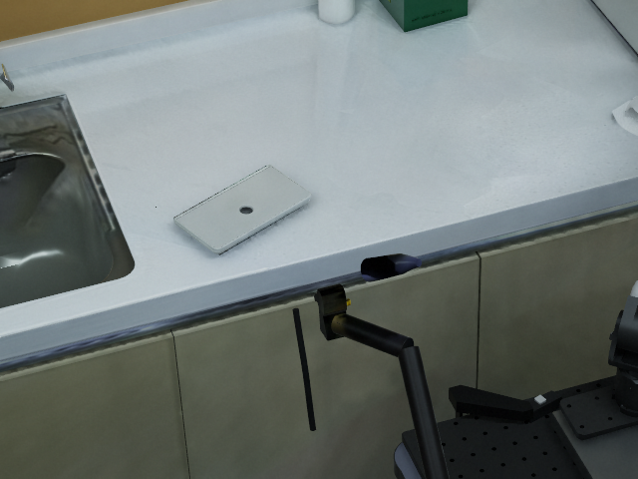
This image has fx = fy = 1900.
- From the camera, how far is the flat rectangular box located at (222, 217)?
A: 1.6 m B: 2.7 m C: 0.9 m
- B
- Judging from the image, how far is the surface at (142, 385) from the flat rectangular box located at (222, 217)?
A: 0.1 m B: 0.3 m C: 0.2 m D: 0.5 m
- B
- Less than 6 m between the lens and the surface at (442, 51)?
A: No B: Yes
- B
- what is distance between the surface at (538, 134) and the surface at (636, 92)
A: 0.7 m B: 0.1 m C: 0.2 m D: 0.4 m
- C
- Where along the depth axis is the surface at (614, 386), counting from the camera?
A: 0.9 m B: 1.5 m C: 4.2 m D: 2.5 m
- D
